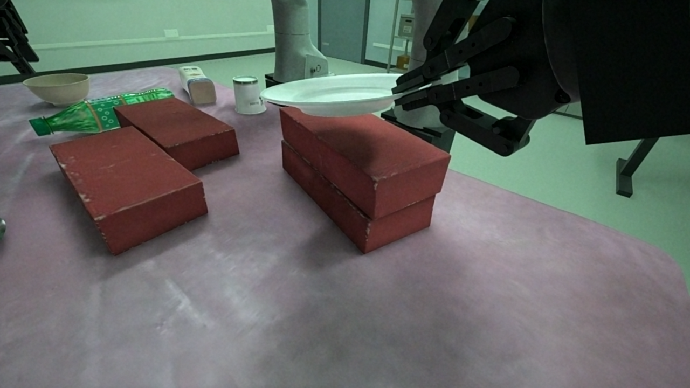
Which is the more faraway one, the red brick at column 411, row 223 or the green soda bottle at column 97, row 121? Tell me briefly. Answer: Looks like the green soda bottle.
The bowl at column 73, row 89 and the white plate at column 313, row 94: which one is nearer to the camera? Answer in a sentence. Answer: The white plate is closer to the camera.
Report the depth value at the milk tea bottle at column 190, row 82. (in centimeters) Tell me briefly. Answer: 70.3 centimeters or so.
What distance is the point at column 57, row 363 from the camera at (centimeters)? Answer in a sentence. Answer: That's 23.1 centimeters.
